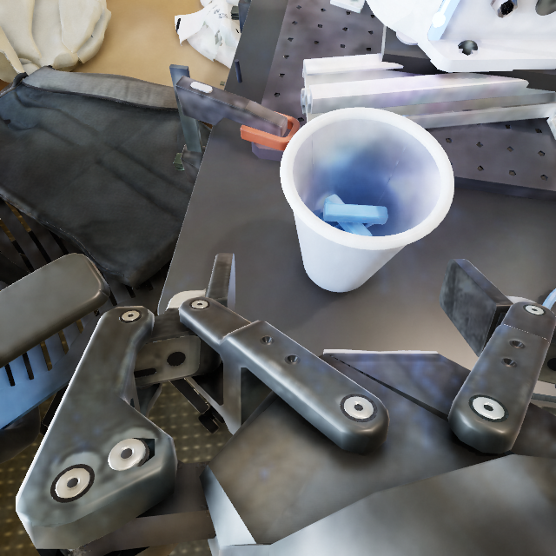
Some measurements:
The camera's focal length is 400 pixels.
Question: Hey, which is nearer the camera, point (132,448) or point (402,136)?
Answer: Point (132,448).

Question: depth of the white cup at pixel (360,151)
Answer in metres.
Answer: 0.243 m.

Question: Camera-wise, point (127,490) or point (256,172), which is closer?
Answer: Point (127,490).

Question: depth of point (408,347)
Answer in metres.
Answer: 0.275 m.

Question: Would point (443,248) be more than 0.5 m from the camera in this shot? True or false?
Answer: False.

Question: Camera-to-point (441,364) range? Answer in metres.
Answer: 0.099 m.

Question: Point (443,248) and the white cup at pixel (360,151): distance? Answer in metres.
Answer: 0.115 m.

